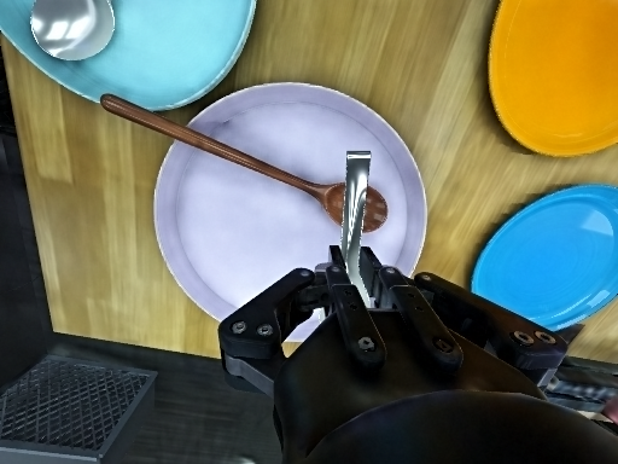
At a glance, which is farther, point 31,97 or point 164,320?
point 164,320

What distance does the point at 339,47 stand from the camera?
167 millimetres

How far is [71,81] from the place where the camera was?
0.517 feet

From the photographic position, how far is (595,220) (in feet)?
0.716

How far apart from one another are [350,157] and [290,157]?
76 millimetres

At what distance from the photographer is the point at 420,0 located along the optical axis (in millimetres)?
158

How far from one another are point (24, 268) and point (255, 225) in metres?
1.538

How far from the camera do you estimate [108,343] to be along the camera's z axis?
1184 mm

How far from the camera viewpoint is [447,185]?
0.206 metres

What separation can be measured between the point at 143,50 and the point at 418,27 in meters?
0.210

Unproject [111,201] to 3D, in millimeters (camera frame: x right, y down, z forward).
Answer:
(-188, -29, 204)

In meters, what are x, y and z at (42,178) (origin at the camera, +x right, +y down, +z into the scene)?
(-0.243, -0.049, 0.195)

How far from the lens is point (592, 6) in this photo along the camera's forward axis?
0.160 meters

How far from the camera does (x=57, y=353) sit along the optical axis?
119.9 centimetres

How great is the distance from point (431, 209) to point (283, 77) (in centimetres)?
18.0

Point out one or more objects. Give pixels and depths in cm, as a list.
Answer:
- brown wooden spoon (129, 111): 14.7 cm

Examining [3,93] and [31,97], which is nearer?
[31,97]

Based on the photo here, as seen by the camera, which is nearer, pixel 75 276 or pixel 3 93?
pixel 75 276
